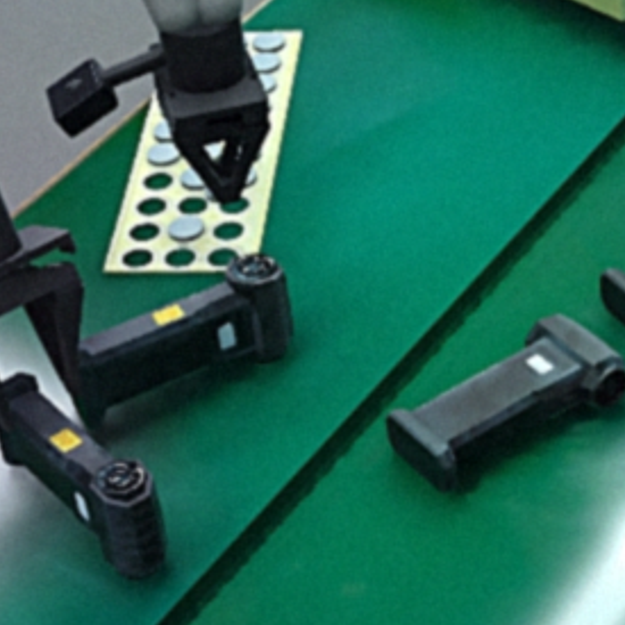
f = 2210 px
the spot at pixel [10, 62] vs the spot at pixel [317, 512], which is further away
spot at pixel [10, 62]
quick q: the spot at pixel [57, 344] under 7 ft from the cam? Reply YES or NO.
YES.
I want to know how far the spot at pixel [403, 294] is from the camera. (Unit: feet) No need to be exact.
5
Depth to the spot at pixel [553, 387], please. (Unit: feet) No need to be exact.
5
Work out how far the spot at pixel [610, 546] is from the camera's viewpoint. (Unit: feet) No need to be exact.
4
